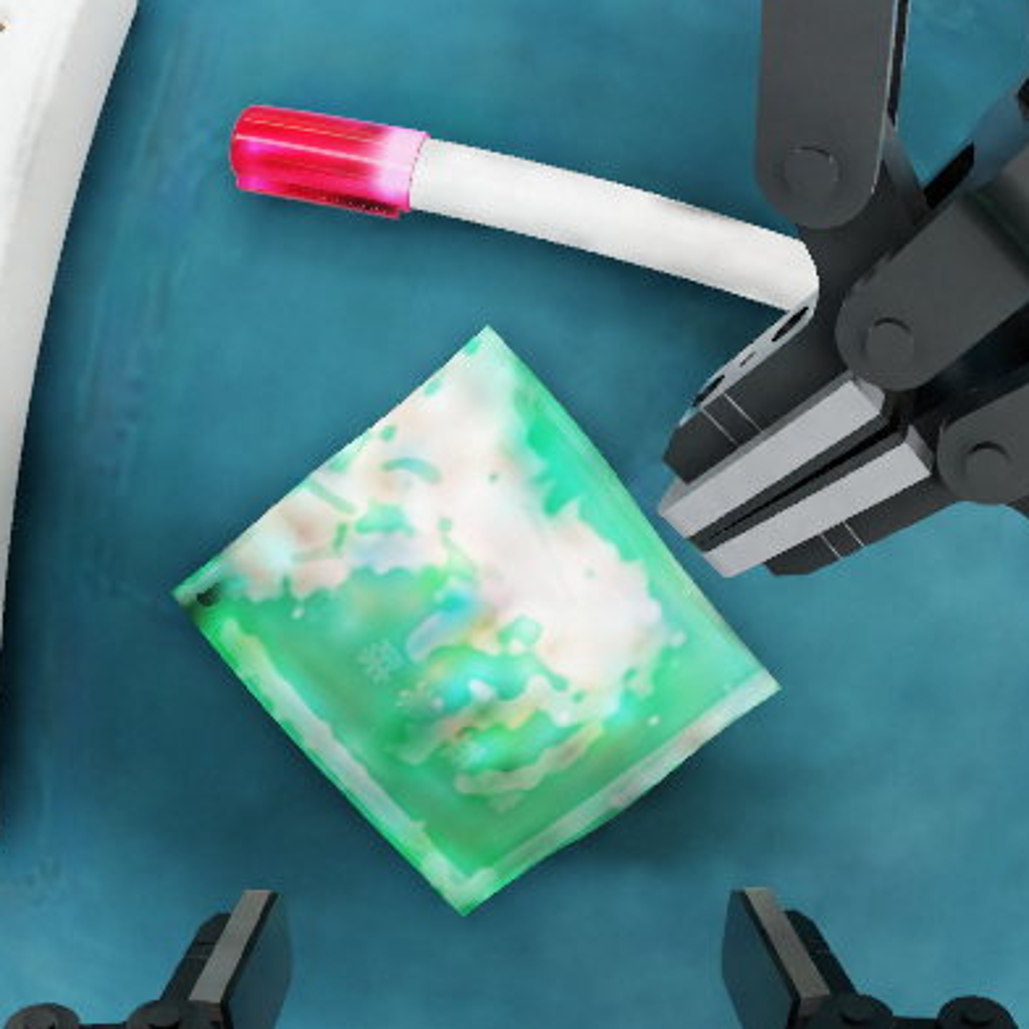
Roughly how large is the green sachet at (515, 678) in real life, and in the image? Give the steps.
Real size ≈ 9.8 cm
Edge pixels: (331, 459), (624, 808)
Size in the image = √((624 - 331)² + (808 - 459)²) = 456 px
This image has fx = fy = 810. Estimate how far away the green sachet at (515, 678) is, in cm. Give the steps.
Depth = focal length × real size / size in the image = 810 × 9.8 / 456 = 17.4 cm
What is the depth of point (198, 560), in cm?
16.7
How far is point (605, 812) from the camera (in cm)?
16.9
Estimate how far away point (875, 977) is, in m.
0.18
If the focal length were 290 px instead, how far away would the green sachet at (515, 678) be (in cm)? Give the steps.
Depth = focal length × real size / size in the image = 290 × 9.8 / 456 = 6.2 cm
